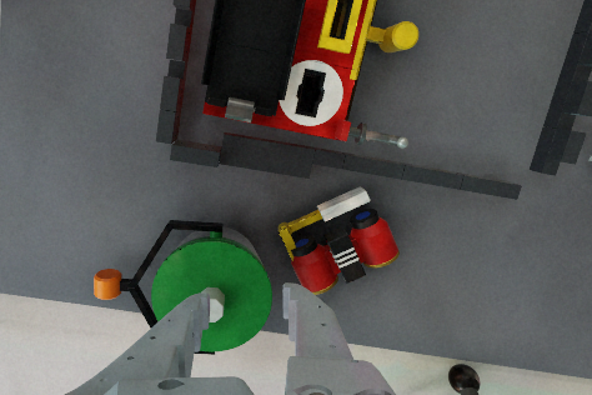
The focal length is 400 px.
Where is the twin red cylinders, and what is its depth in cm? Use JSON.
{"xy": [311, 265], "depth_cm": 20.6}
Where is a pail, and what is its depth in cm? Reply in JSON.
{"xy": [113, 278], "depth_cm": 19.4}
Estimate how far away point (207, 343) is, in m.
0.20
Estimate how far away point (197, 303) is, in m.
0.13
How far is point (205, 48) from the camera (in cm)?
20.5
